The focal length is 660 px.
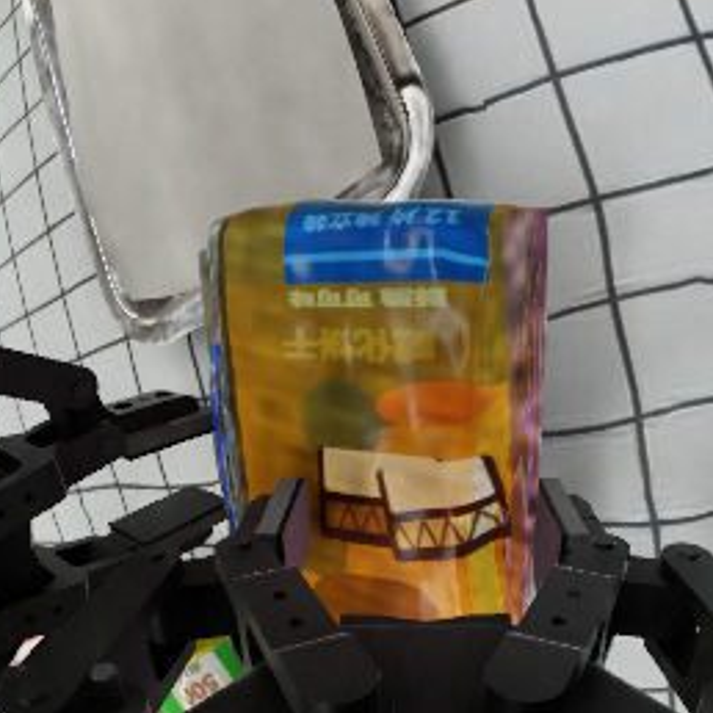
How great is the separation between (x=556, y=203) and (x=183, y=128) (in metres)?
0.164

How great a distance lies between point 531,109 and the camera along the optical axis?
201 millimetres

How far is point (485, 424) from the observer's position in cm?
16.2

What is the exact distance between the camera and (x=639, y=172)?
0.611 ft

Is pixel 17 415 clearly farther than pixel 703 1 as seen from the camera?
Yes

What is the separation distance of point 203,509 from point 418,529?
0.080m

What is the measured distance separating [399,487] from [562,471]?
0.250 ft

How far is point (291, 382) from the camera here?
17.9 centimetres

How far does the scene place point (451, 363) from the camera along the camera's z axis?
159 millimetres

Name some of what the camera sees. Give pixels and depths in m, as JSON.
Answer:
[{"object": "white sheet", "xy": [208, 114], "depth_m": 0.263}]

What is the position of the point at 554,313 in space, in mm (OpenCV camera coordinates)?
(65, -15, 211)

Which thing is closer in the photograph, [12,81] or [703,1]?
[703,1]

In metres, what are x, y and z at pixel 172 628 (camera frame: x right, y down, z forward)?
(-0.040, 0.057, 0.130)

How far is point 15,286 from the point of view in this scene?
1.259 feet

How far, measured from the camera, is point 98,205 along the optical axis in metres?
0.281

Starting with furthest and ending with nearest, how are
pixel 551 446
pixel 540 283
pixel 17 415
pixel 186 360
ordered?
pixel 17 415 → pixel 186 360 → pixel 551 446 → pixel 540 283

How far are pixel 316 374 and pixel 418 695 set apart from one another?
100mm

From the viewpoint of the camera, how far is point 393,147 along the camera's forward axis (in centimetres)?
22.8
